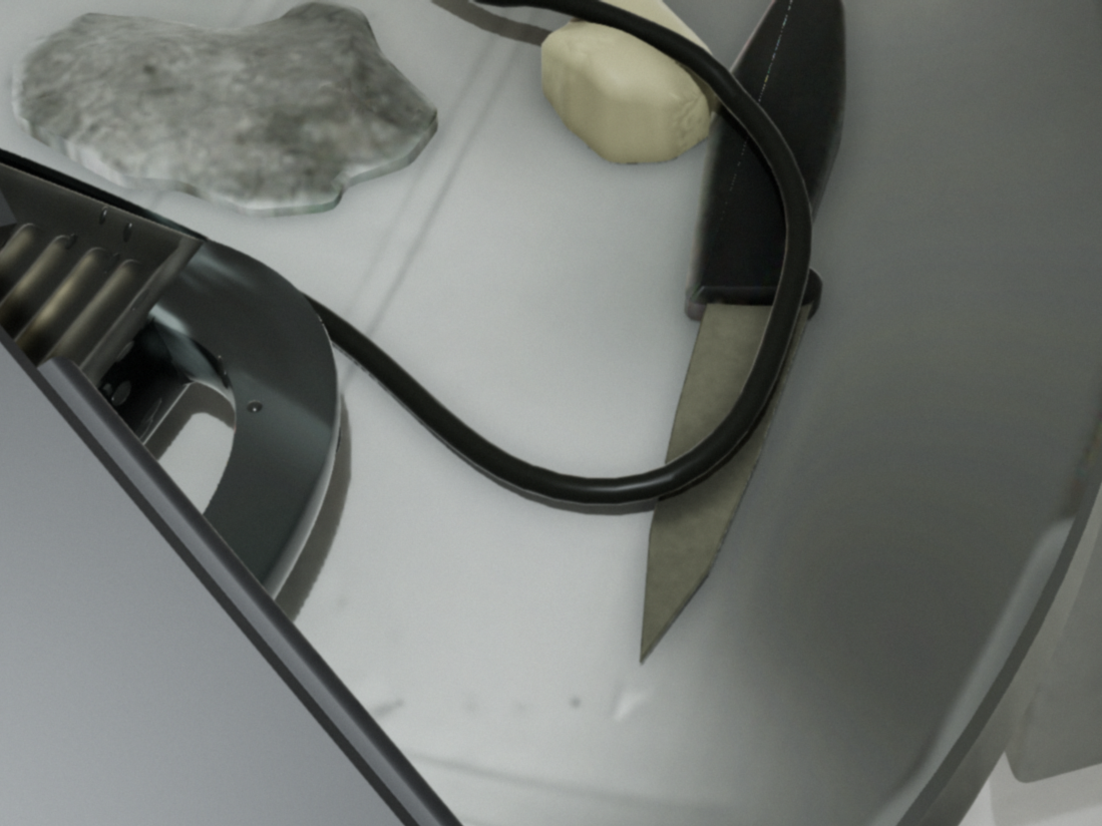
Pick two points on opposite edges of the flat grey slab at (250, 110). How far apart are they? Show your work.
Real size ≈ 12.1 cm
Opposite edges: (17, 125), (430, 100)
Size in pixels = √((430 − 17)² + (125 − 100)²) = 414 px
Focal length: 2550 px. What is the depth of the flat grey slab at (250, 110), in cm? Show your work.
Distance from the camera = focal length × real size / size in pixels = 2550 × 12.1 / 414 = 74.5 cm
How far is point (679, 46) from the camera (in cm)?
72.2
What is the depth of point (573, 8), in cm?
73.6
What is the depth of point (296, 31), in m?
0.763
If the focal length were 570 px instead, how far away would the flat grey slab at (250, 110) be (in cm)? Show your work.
Distance from the camera = focal length × real size / size in pixels = 570 × 12.1 / 414 = 16.7 cm
